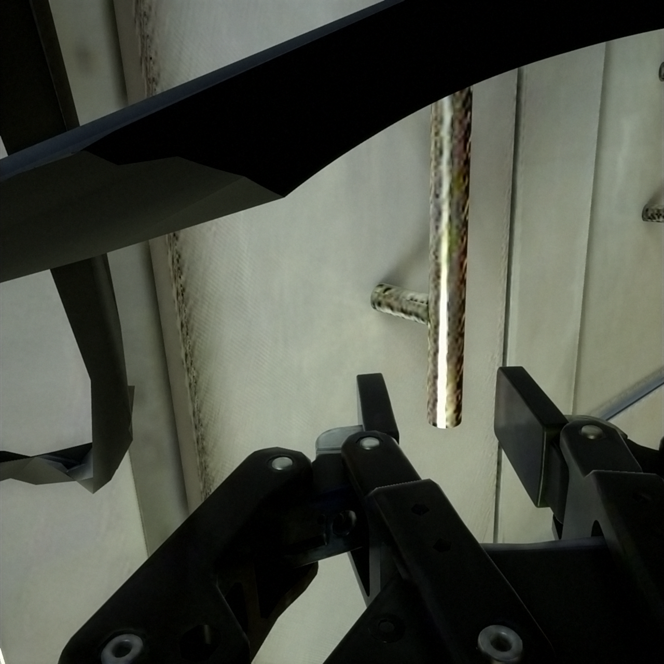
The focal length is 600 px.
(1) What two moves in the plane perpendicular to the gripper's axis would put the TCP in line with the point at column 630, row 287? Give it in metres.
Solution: Right 0.154 m and down 0.015 m.
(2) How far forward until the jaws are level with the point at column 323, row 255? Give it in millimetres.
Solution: 34 mm.
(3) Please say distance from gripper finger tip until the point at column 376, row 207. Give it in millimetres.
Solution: 70 mm.
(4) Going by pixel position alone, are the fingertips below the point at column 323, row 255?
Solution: Yes.
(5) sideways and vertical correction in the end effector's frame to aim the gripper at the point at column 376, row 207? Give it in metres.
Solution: Left 0.014 m and up 0.049 m.
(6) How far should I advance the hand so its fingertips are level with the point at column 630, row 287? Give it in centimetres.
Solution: 18.5 cm.
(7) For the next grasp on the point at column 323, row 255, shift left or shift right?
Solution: Left.
